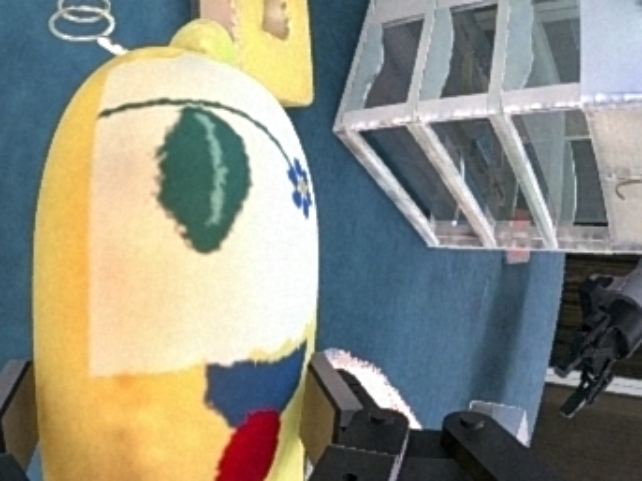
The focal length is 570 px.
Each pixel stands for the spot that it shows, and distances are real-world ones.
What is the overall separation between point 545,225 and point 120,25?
0.37m

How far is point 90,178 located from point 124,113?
1.6cm

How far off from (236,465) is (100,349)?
0.04 m

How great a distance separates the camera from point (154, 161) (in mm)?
111

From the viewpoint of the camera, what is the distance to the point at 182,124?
0.378ft

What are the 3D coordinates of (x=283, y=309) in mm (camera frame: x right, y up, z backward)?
(-8, -15, -126)

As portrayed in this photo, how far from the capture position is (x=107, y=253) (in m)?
0.11

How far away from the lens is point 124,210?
0.359ft

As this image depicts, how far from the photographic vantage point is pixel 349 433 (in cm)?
10.7

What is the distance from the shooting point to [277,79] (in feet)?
1.04

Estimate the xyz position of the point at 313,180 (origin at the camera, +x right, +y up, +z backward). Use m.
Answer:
(-0.005, 0.042, -0.403)

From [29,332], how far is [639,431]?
1623mm

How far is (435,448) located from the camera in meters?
0.11

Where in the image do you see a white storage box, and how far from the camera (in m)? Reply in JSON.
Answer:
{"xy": [594, 100], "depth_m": 0.314}

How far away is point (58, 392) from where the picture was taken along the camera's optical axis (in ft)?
0.38
